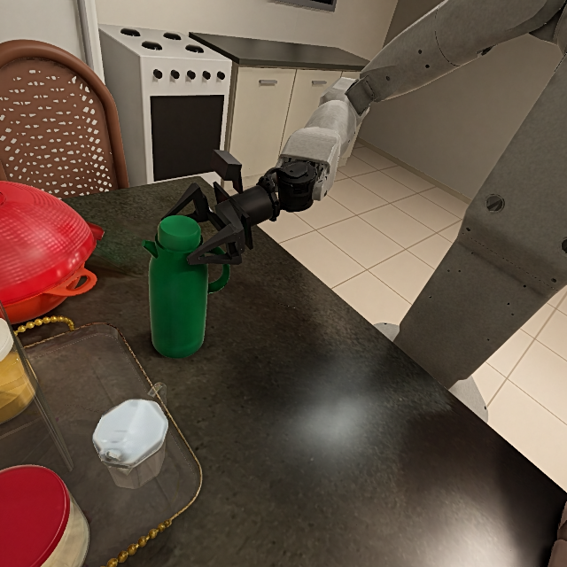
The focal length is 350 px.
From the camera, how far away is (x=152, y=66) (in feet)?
5.382

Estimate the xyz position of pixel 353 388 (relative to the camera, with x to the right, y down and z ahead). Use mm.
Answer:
(135, 203, 673)

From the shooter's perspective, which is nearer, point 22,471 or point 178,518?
point 22,471

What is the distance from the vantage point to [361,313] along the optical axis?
1.923 metres

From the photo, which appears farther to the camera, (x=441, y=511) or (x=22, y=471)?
(x=441, y=511)

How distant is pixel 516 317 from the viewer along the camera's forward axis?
635mm

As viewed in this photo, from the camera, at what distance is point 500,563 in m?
0.507

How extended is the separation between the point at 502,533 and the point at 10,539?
64.5 centimetres

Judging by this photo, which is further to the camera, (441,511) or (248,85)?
(248,85)

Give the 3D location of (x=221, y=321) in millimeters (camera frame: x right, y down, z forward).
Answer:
(-131, 79, 726)

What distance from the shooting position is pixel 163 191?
1.039m

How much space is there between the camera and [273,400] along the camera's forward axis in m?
0.619

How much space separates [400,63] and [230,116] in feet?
5.694

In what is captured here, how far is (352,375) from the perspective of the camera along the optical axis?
0.695m

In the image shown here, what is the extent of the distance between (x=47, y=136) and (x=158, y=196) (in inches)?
11.42

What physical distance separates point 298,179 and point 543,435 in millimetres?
1776

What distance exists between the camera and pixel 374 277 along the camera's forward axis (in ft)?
7.167

